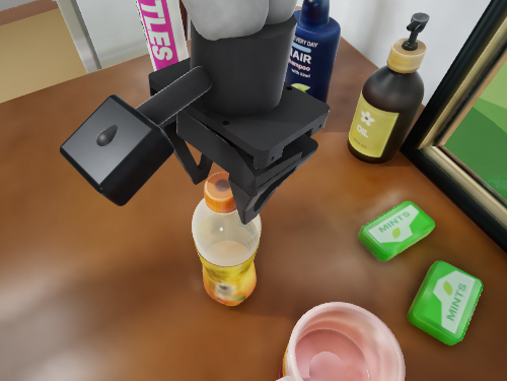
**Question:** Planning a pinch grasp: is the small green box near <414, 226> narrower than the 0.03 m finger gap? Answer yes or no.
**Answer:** no

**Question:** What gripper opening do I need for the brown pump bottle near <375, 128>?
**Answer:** The brown pump bottle near <375, 128> is roughly 0.072 m across.

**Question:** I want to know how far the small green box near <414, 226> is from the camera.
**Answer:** The small green box near <414, 226> is at a depth of 0.455 m.

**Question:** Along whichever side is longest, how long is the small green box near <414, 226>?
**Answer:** At full length, the small green box near <414, 226> measures close to 0.087 m.

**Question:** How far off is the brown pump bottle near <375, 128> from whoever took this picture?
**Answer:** The brown pump bottle near <375, 128> appears at a camera distance of 0.488 m.

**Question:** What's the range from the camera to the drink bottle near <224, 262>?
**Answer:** Looking through the camera, the drink bottle near <224, 262> is about 0.335 m away.

